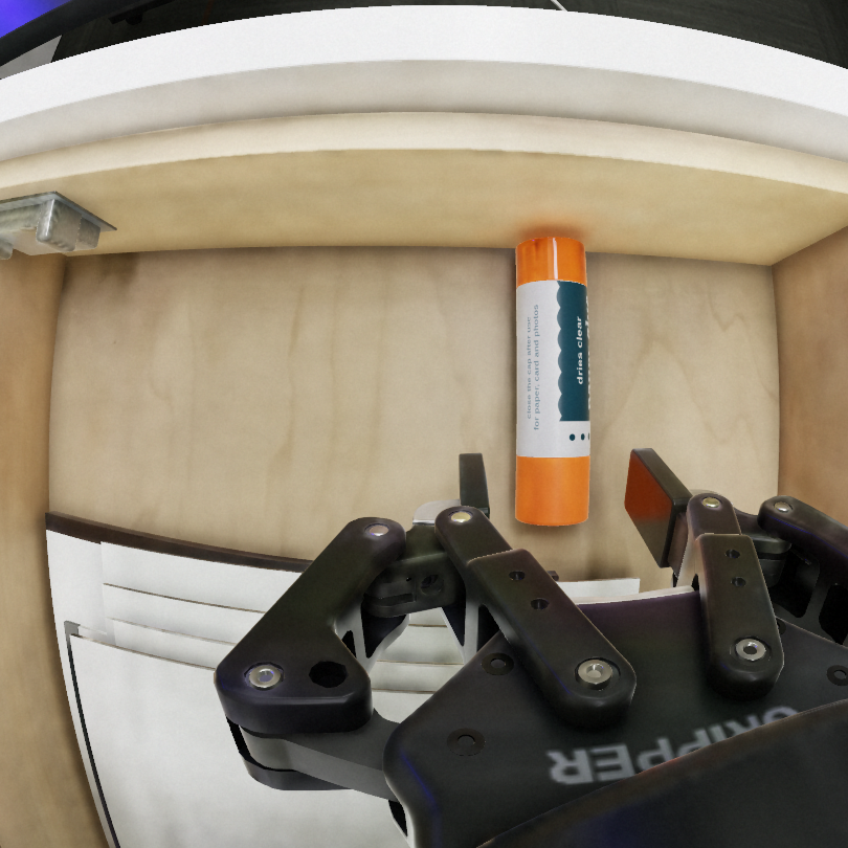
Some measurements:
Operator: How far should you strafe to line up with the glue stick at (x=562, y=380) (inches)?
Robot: right 0.2
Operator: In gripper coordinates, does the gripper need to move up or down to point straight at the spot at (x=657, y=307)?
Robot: up
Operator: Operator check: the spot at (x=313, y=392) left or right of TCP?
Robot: left
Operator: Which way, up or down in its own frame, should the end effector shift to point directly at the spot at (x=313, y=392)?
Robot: up
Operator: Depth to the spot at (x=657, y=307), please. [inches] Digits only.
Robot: 8.3
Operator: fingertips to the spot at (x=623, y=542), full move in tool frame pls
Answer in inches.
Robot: right 1.5 / down 1.7 / forward 1.0
